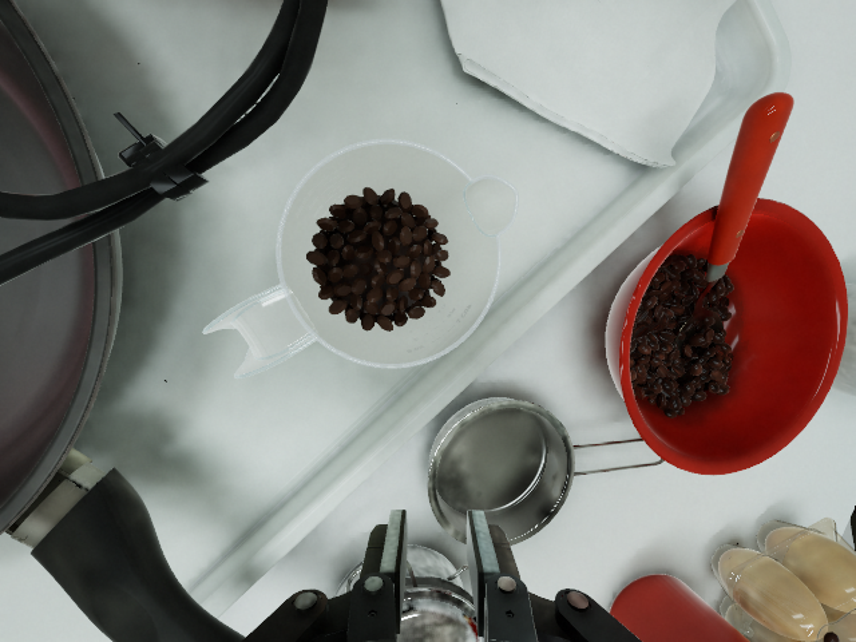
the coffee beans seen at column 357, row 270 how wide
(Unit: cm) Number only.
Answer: 6.7
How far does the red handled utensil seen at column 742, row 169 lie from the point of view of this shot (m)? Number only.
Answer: 0.174
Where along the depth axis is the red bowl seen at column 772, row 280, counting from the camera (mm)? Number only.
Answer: 250
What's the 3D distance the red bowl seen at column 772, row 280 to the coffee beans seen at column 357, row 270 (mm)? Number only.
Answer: 273
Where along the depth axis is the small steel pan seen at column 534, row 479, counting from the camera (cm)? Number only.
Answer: 26.4
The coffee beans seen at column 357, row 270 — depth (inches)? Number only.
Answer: 7.5
